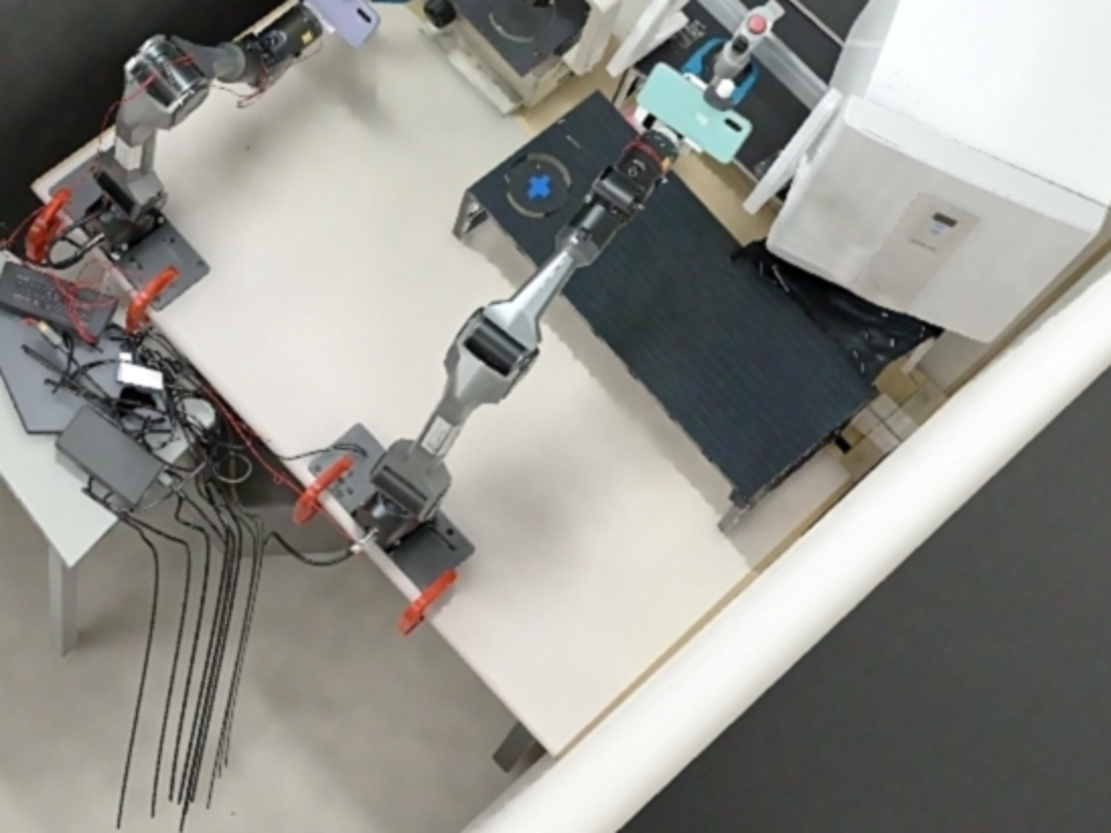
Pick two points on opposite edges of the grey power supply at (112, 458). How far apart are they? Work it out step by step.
True size ≈ 14.6 cm
Edge pixels: (68, 423), (150, 488)
Apparent size = √((150 − 68)² + (488 − 423)²) = 105 px
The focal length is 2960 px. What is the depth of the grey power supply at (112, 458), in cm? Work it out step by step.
Distance = focal length × true size / apparent size = 2960 × 14.6 / 105 = 411.6 cm
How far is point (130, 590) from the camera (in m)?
4.788
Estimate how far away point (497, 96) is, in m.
4.325
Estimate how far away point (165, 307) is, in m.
4.171
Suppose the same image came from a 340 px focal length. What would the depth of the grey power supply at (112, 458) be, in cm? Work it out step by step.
Distance = focal length × true size / apparent size = 340 × 14.6 / 105 = 47.3 cm
